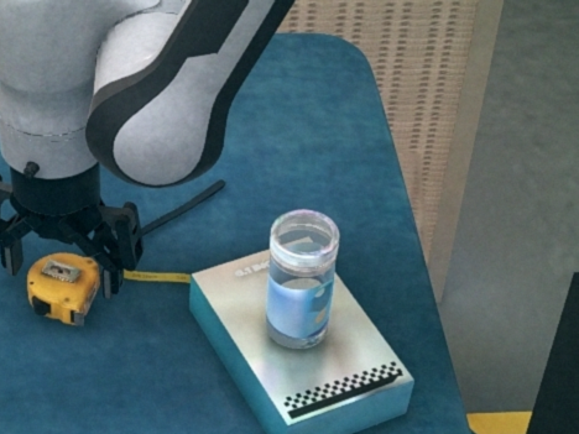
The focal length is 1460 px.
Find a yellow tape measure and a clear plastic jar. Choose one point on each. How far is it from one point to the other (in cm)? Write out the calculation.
Yellow tape measure: pixel (50, 296), depth ≈ 129.9 cm
Clear plastic jar: pixel (288, 310), depth ≈ 120.3 cm
Offset across the image ≈ 20.6 cm
Depth offset = 129.9 - 120.3 = 9.6 cm
Total distance = sqrt(offset across the image^2 + depth offset^2) = sqrt(20.6^2 + 9.6^2) = 22.7 cm
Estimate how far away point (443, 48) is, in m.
2.040
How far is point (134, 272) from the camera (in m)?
1.357
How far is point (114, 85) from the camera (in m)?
1.041
